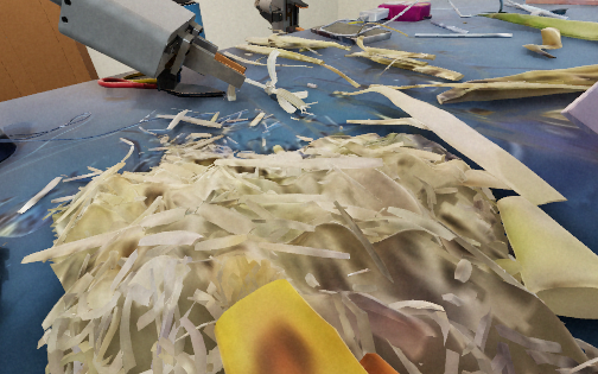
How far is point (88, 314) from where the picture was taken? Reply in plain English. Depth: 0.091 meters.
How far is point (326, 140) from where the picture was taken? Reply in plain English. Depth: 0.237 meters.
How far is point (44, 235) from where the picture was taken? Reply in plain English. Depth: 0.161 meters.
